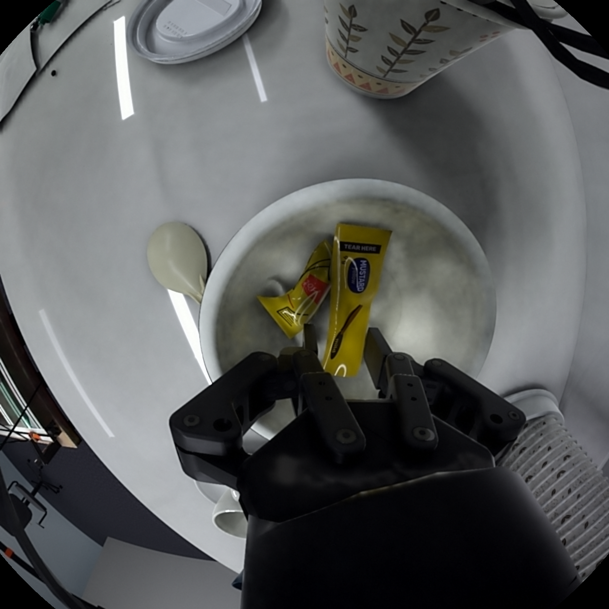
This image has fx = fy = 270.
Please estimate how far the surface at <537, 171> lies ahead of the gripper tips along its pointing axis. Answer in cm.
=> The gripper's remaining advance to be level with the surface at <537, 171> is 0.7 centimetres.
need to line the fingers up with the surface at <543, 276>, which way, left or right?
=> Aligning the TCP with the surface at <543, 276> requires a shift to the right.
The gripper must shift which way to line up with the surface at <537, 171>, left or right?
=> The surface at <537, 171> lies to the gripper's right.
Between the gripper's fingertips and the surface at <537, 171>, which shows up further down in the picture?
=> The gripper's fingertips are further down in the picture.
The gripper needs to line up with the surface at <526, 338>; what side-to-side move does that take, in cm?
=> The lateral move that lines the hand up with the surface at <526, 338> is 17.6 centimetres to the right.
